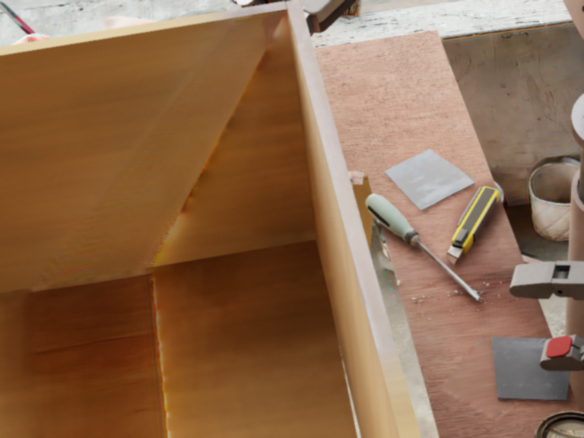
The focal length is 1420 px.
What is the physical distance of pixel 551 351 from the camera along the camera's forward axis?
1673 mm

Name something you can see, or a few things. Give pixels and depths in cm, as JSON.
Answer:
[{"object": "thin square sheet", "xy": [430, 171], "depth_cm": 201.0}]

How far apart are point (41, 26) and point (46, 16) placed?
44mm

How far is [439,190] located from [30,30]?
135.9cm

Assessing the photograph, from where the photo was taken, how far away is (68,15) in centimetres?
355.5

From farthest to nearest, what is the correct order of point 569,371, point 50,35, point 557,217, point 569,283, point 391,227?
point 50,35 → point 557,217 → point 391,227 → point 569,371 → point 569,283

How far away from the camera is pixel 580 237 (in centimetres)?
185.6

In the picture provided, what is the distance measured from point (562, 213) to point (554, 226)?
0.05 m

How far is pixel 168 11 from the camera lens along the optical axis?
352.5 cm

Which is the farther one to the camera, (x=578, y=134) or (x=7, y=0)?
(x=7, y=0)

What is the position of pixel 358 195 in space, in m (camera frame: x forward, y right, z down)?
(2.430, 0.114, -0.041)

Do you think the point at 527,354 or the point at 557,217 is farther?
the point at 557,217

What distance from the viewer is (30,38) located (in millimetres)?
2829

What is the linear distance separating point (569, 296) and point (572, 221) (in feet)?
0.99

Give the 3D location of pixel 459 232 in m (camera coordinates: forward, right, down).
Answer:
(1.892, 0.223, 0.018)

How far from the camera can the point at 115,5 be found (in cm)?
356.9

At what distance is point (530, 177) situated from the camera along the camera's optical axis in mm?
2991

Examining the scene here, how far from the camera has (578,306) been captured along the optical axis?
1.94m
